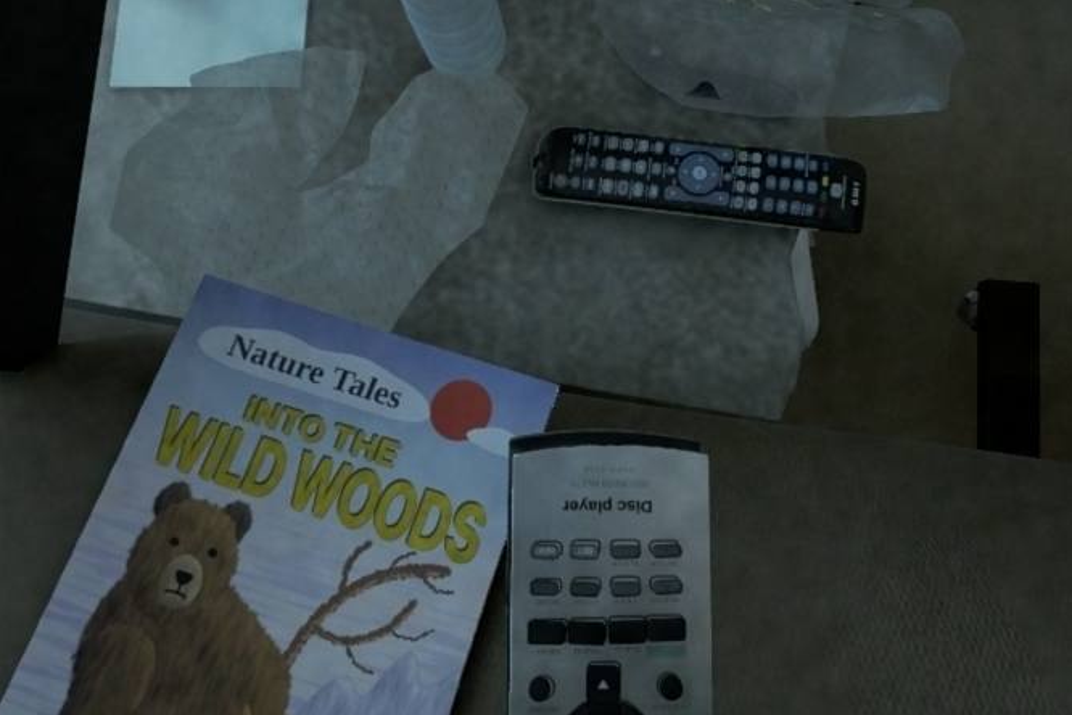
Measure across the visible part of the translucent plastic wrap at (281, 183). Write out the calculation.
Real size ≈ 23.9 cm
Edge pixels: (124, 160), (485, 213)
Size in pixels = √((485 − 124)² + (213 − 160)²) = 365 px
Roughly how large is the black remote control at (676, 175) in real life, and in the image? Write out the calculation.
Real size ≈ 20.7 cm
Edge pixels: (532, 159), (865, 197)
Size in pixels = √((865 − 532)² + (197 − 159)²) = 335 px
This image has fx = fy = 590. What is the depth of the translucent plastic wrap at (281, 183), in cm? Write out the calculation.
Depth = focal length × real size ÷ size in pixels = 590 × 23.9 ÷ 365 = 38.6 cm
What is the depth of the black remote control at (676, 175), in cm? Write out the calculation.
Depth = focal length × real size ÷ size in pixels = 590 × 20.7 ÷ 335 = 36.5 cm
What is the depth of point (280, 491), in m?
0.226
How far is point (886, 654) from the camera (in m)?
0.222
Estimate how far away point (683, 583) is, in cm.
15.1
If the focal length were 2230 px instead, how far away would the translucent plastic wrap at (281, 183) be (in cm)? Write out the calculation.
Depth = focal length × real size ÷ size in pixels = 2230 × 23.9 ÷ 365 = 146.0 cm
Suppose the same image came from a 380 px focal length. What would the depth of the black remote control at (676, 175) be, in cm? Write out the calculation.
Depth = focal length × real size ÷ size in pixels = 380 × 20.7 ÷ 335 = 23.5 cm
